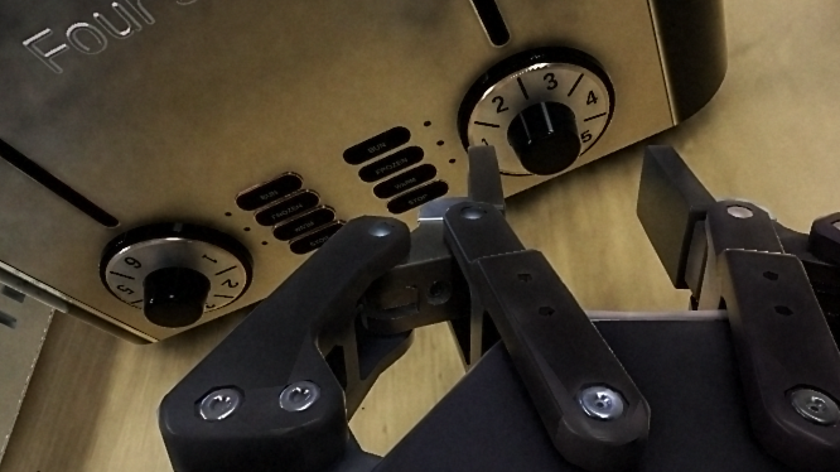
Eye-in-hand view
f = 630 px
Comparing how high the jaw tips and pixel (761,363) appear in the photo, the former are higher.
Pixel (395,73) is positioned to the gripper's left.
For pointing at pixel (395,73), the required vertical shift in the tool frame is up.
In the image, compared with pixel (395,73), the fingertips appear lower.
